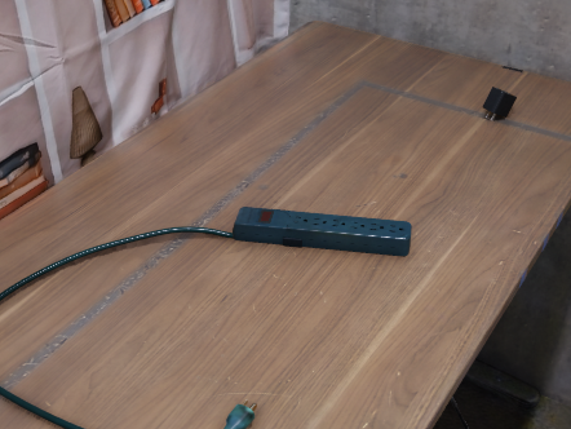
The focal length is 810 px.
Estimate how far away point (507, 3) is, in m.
1.639
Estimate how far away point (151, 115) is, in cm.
149.8
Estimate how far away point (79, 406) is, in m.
0.958
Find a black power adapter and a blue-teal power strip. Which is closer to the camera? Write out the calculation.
Black power adapter: at (494, 101), depth ≈ 148.9 cm
Blue-teal power strip: at (361, 234), depth ≈ 117.7 cm
Comparison: 117.7 < 148.9
Closer: blue-teal power strip
